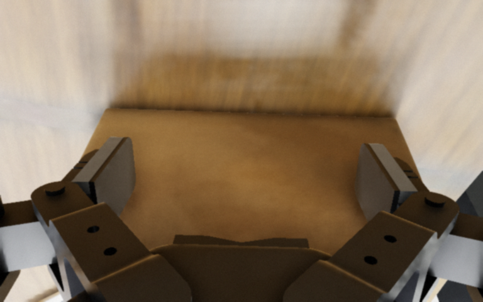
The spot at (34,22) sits 11.5 centimeters from the gripper's fingertips.
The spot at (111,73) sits 8.7 centimeters from the gripper's fingertips.
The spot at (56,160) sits 13.9 centimeters from the gripper's fingertips.
